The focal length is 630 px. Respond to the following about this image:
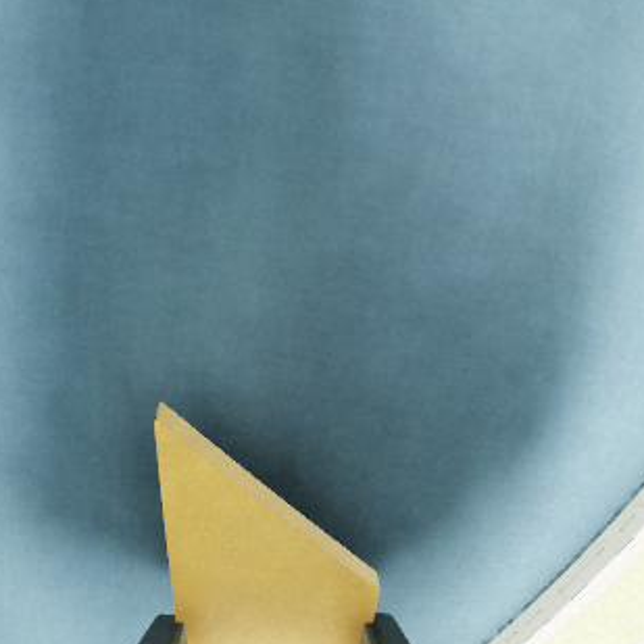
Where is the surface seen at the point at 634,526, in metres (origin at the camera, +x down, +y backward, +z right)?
(0.036, -0.101, 0.058)

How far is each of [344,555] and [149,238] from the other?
51 mm

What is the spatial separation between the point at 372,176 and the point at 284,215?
0.012 meters

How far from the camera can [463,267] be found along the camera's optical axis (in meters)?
0.082

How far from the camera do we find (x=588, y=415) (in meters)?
0.095

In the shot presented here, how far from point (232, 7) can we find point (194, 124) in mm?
15

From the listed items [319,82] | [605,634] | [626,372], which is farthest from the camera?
[605,634]

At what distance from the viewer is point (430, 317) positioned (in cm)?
8.5

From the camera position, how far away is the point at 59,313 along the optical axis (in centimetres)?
8.1

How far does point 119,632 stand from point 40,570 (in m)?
0.023

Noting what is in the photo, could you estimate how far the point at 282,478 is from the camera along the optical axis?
0.314ft

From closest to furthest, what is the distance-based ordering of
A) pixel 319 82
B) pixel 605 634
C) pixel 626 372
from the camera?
pixel 319 82, pixel 626 372, pixel 605 634

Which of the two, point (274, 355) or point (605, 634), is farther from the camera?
point (605, 634)

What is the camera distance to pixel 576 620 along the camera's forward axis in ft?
0.358

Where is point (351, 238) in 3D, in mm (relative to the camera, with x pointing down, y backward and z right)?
(-11, -79, 4)

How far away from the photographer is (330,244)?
80 mm

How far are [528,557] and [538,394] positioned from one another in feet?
0.123

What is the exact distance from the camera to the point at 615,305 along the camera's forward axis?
8.6cm

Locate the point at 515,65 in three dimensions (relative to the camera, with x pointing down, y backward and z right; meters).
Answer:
(-0.032, -0.071, 0.024)

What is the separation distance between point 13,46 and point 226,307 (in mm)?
44

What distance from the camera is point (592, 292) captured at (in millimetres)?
85
